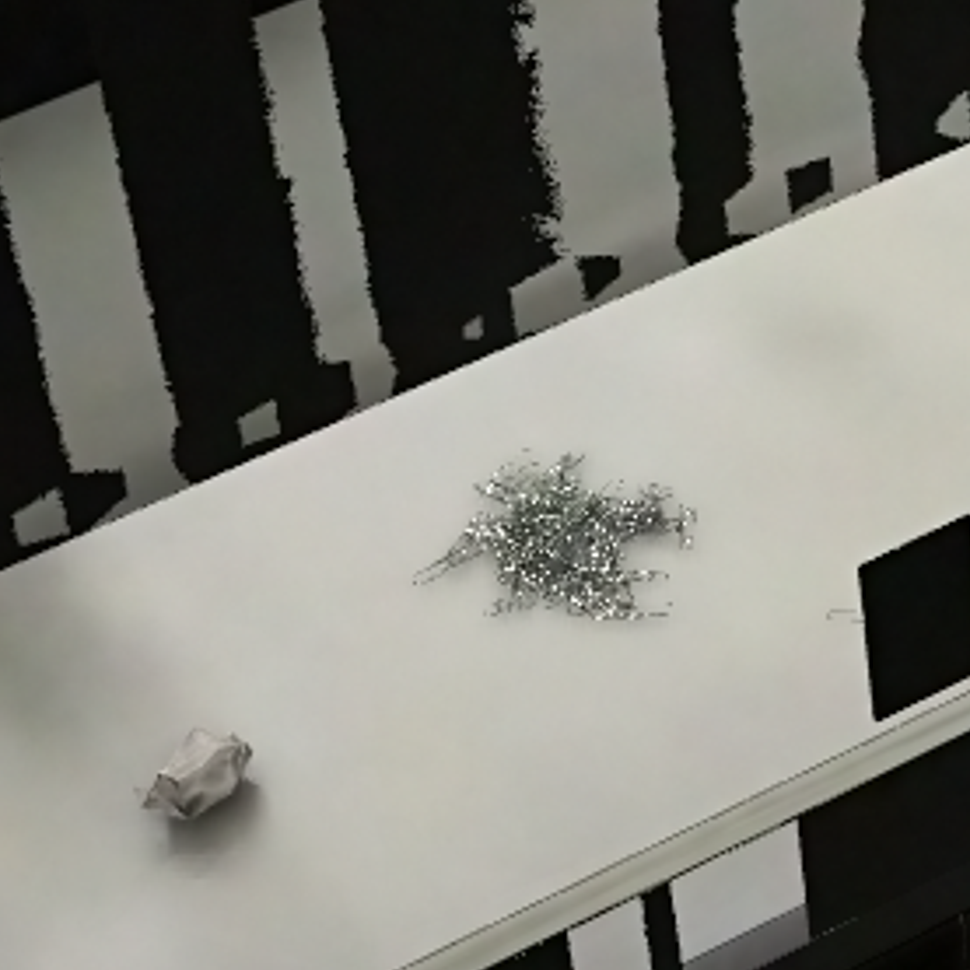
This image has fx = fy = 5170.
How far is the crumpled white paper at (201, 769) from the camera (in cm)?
290.5
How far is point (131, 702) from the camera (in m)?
3.00
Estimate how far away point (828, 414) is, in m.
3.16
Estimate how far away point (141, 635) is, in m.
3.04
